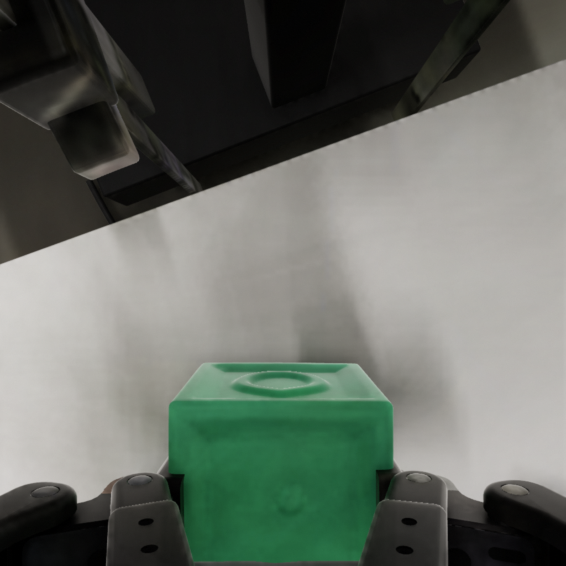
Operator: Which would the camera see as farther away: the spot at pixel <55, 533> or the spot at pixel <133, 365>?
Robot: The spot at pixel <133, 365>.
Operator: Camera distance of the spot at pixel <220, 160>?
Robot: About 646 millimeters.
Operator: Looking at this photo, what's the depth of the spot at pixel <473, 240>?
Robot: I'd say 204 millimeters.
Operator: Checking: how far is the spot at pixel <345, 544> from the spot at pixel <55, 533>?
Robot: Looks like 66 millimeters.
